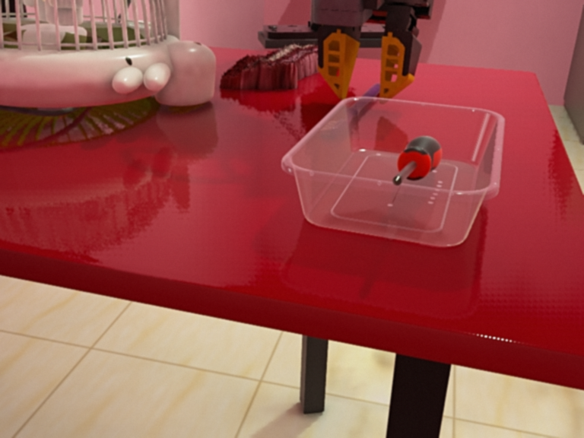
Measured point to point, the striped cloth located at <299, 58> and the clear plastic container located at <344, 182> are 40.2 centimetres apart.
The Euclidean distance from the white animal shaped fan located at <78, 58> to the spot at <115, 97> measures 4.4 centimetres.
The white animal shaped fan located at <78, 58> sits 48.4 centimetres from the camera.
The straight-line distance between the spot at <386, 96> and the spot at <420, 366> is 30.2 centimetres.
